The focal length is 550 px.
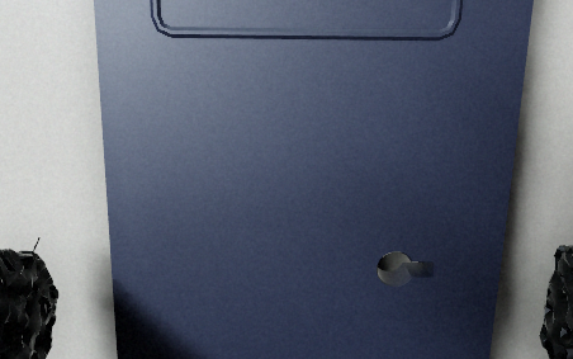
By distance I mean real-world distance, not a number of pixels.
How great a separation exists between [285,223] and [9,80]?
0.199 feet

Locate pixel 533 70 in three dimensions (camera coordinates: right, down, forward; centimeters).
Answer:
(4.7, -2.1, 10.6)

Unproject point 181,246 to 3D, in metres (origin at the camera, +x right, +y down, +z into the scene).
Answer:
(-0.020, 0.013, 0.102)

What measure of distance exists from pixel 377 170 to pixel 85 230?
0.061 metres

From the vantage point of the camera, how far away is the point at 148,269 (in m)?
0.103

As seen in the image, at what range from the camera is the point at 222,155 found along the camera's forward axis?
9.8 cm

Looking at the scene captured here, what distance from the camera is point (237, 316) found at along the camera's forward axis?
10.5 cm

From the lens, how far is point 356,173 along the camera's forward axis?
0.325ft

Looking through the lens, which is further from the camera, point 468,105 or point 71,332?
point 71,332

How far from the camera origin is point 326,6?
93mm

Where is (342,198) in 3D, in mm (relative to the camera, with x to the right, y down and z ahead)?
(10, 4, 100)

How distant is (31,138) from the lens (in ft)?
0.356

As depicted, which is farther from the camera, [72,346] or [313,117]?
[72,346]

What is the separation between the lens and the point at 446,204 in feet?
0.329

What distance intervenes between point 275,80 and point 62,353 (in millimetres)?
76

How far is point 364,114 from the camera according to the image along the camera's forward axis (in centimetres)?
9.7

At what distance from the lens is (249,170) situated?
99 mm

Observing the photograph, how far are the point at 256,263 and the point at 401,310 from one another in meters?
0.029

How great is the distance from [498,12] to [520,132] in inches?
1.02

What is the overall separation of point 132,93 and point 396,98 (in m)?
0.046
